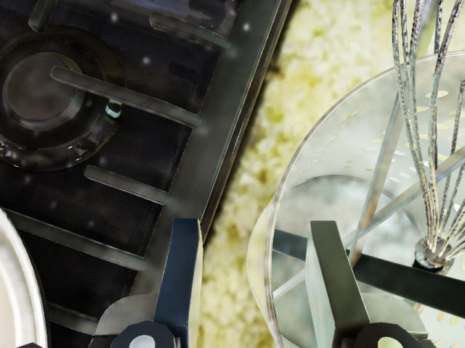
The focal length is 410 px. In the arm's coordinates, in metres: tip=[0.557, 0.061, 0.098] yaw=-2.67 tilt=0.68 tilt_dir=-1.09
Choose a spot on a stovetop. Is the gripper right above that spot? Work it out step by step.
Stovetop: at (190, 199)
Spot straight below the gripper: (244, 250)
Gap right in the image ≈ -0.035 m
Gap up in the image ≈ 0.033 m
Image right, in the arm's axes = (cos(yaw), sin(yaw)) = (cos(-2.67), sin(-2.67)) = (-0.891, -0.454)
Image up, in the arm's axes = (-sin(yaw), cos(yaw)) = (0.454, -0.891)
Move = gap right * image right + gap up * image up = -0.035 * (-0.891, -0.454) + 0.033 * (0.454, -0.891) = (0.046, -0.014) m
Goal = tip + move = (0.557, 0.061) + (0.046, -0.014) = (0.603, 0.047) m
Length of the move = sqrt(0.046^2 + (-0.014)^2) = 0.048 m
Lined up (within 0.02 m)? 0.048 >= 0.02, so no
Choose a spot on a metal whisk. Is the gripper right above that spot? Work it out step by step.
Metal whisk: at (426, 250)
Spot straight below the gripper: (244, 250)
Gap right in the image ≈ 0.074 m
Gap up in the image ≈ -0.001 m
Image right, in the arm's axes = (cos(yaw), sin(yaw)) = (cos(-2.67), sin(-2.67)) = (-0.891, -0.454)
Image up, in the arm's axes = (-sin(yaw), cos(yaw)) = (0.454, -0.891)
Move = gap right * image right + gap up * image up = 0.074 * (-0.891, -0.454) + (-0.001) * (0.454, -0.891) = (-0.066, -0.033) m
Goal = tip + move = (0.557, 0.061) + (-0.066, -0.033) = (0.491, 0.028) m
Length of the move = sqrt((-0.066)^2 + (-0.033)^2) = 0.074 m
Lined up (within 0.02 m)? 0.074 >= 0.02, so no
